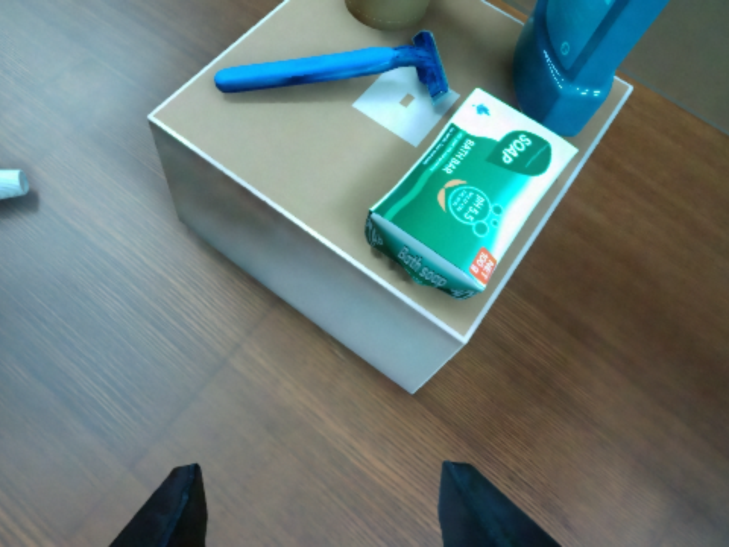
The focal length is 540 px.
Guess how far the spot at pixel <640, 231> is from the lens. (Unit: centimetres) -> 39.7 centimetres.
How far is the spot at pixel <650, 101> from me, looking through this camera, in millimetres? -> 452 millimetres.
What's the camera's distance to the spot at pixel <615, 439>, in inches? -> 13.1 inches.
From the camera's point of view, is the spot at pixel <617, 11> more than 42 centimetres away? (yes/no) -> No.
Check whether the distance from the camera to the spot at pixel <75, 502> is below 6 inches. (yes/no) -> No.
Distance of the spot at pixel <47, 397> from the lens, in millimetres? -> 289 millimetres.
